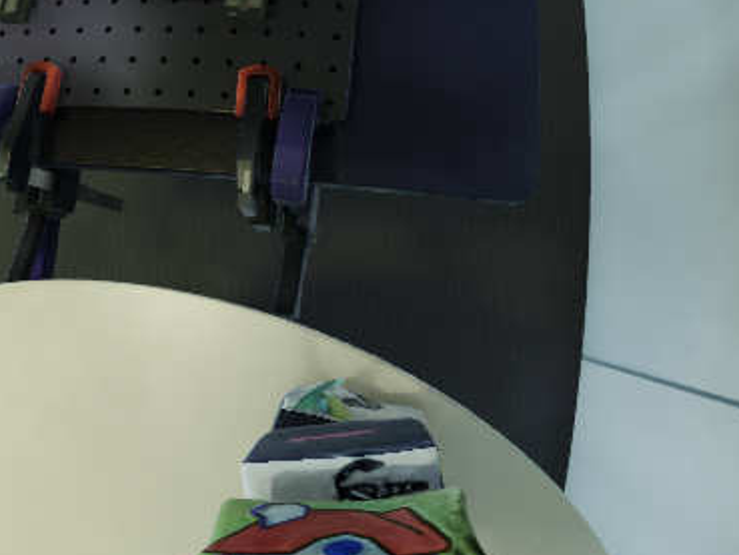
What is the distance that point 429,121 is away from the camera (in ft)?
1.355

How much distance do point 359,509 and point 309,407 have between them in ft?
0.426

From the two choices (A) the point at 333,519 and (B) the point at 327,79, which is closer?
(A) the point at 333,519

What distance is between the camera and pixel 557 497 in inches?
14.87

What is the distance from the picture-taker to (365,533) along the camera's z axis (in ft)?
0.480

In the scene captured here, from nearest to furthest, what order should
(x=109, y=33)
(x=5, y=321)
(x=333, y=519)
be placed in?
(x=333, y=519) → (x=5, y=321) → (x=109, y=33)

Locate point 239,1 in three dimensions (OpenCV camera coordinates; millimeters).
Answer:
(-90, -194, 367)

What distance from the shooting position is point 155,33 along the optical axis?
38.7cm

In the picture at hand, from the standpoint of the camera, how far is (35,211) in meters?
0.447

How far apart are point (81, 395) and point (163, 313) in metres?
0.086

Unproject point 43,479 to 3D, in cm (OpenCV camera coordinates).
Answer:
(-23.4, 15.0, 35.7)

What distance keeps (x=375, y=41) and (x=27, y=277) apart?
0.348m

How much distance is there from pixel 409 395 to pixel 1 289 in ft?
0.971

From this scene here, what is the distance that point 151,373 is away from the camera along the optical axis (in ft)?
1.187

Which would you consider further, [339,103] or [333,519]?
[339,103]

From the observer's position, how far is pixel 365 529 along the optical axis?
149mm

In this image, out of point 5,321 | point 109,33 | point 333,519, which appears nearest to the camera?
point 333,519

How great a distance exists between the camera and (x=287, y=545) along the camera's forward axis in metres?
0.136

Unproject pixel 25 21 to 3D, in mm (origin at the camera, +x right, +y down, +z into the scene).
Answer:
(-276, -205, 376)

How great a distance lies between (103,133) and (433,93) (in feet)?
0.828

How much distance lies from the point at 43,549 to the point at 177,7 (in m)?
0.427

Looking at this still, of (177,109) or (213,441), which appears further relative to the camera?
(177,109)

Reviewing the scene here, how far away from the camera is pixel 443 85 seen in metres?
0.413
